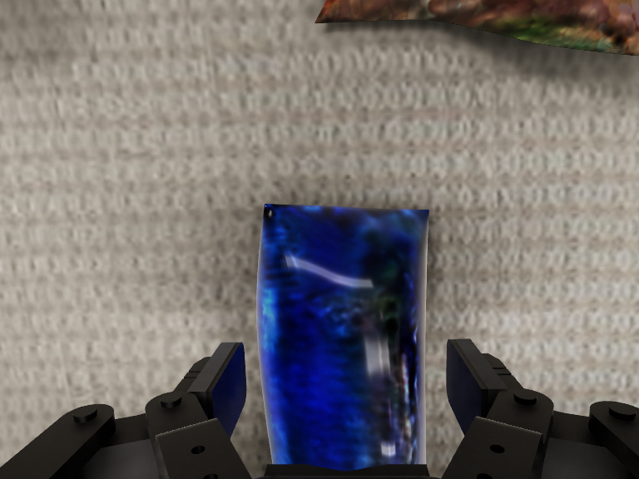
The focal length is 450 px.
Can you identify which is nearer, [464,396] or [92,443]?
[92,443]

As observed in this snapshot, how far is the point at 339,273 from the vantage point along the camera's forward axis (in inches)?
5.49

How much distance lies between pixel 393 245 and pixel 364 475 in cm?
7.3

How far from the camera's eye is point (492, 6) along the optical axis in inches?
5.30

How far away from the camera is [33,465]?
8.8 cm

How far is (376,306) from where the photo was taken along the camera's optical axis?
0.445ft

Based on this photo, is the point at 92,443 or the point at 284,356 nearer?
the point at 92,443

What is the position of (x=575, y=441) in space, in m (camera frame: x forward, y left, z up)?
(0.098, -0.055, -0.044)

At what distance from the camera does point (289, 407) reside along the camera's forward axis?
0.148 metres

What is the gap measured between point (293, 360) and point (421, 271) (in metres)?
0.050

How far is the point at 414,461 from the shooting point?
5.55 inches

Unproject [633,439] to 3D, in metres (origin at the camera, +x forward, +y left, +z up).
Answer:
(0.090, -0.062, -0.040)

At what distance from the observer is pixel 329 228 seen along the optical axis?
0.482 feet

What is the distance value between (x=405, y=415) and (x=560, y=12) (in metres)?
0.125

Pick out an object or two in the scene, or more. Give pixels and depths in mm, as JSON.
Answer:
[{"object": "blue snack package", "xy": [325, 369], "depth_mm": 142}]

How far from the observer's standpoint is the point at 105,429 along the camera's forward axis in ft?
0.336

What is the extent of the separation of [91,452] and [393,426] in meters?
0.081
